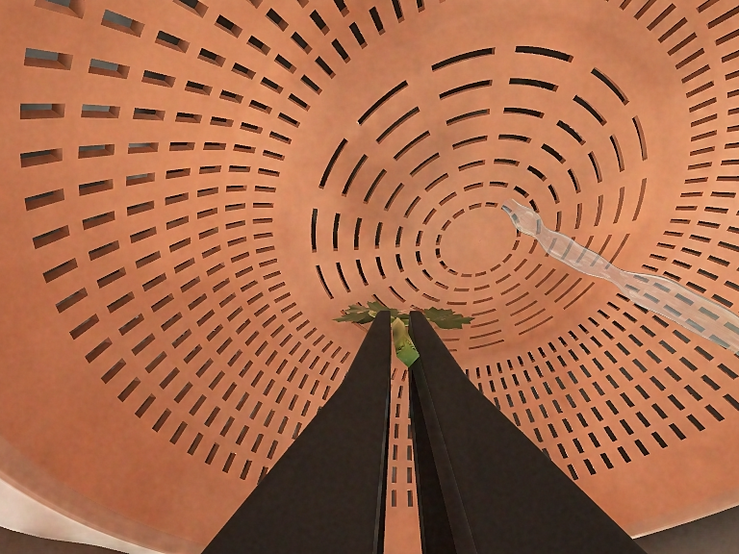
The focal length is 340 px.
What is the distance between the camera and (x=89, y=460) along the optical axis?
0.10 metres

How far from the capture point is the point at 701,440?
160mm

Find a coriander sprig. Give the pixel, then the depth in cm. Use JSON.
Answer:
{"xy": [405, 341], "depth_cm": 6.1}

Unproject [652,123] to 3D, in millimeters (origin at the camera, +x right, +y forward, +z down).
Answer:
(110, 128, -60)

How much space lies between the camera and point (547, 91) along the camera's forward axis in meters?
0.12

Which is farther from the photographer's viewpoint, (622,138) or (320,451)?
(622,138)

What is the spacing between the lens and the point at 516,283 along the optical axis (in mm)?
173

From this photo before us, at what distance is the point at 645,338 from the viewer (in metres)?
0.18

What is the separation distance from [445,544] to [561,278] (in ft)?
0.48

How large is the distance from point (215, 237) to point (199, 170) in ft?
0.08

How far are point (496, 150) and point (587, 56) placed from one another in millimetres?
40

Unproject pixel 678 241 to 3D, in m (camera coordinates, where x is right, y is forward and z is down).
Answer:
(0.148, 0.157, -0.017)

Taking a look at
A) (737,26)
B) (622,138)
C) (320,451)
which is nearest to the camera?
(320,451)

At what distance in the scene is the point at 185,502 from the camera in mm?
126

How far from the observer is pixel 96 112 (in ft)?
0.25

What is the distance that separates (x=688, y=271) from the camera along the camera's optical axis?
0.525ft

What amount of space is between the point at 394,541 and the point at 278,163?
185 mm

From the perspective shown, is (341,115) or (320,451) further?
(341,115)
